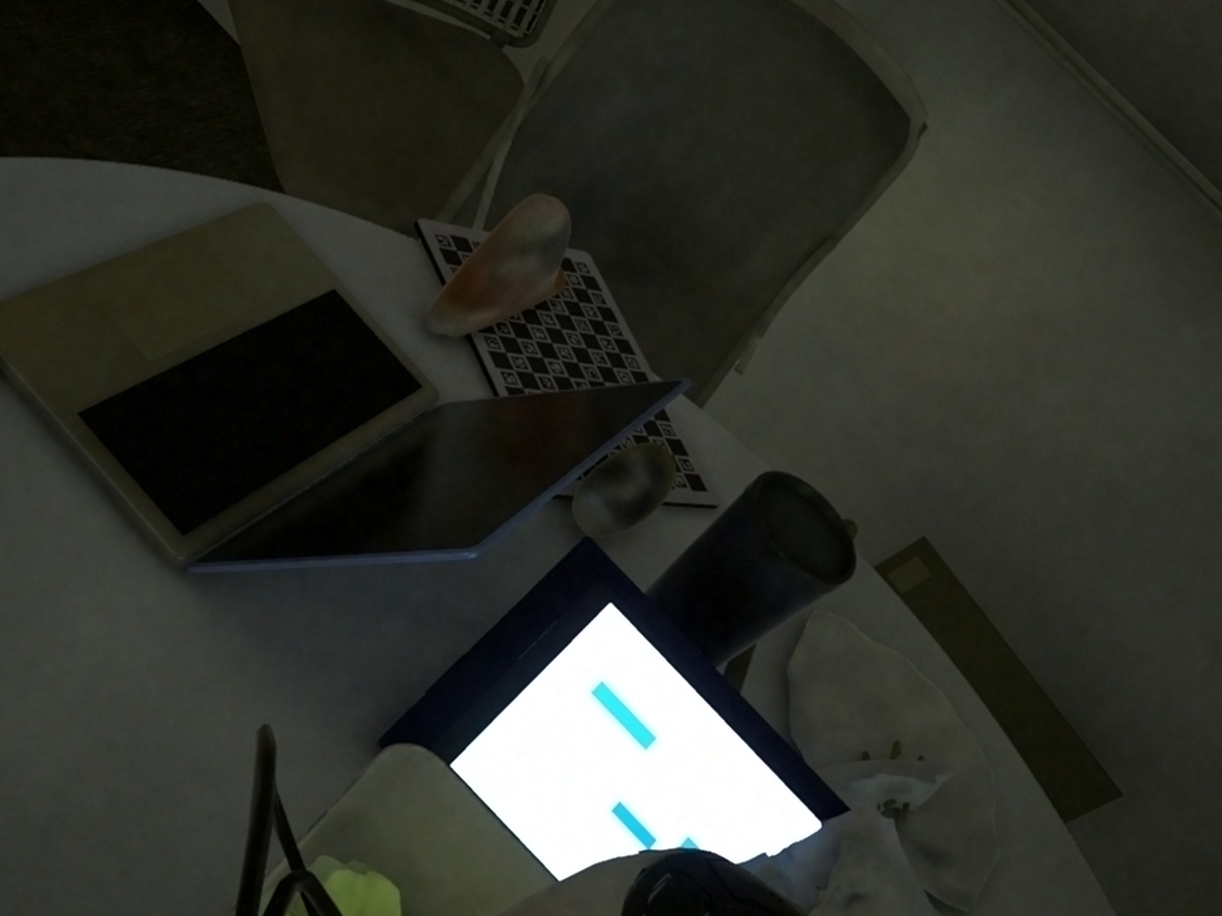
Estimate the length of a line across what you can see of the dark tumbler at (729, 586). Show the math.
Real span: about 8.0 cm
Edges: (693, 542), (768, 634)
Apparent span = sqrt((768 - 693)^2 + (634 - 542)^2) = 119 px
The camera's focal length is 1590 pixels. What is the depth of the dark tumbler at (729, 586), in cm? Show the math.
Distance from the camera = focal length * real span / apparent span = 1590 * 8.0 / 119 = 106.9 cm
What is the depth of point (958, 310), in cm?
228.8
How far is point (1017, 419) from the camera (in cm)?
230.4
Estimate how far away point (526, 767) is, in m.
1.016
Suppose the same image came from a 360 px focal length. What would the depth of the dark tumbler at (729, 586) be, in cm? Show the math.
Distance from the camera = focal length * real span / apparent span = 360 * 8.0 / 119 = 24.2 cm
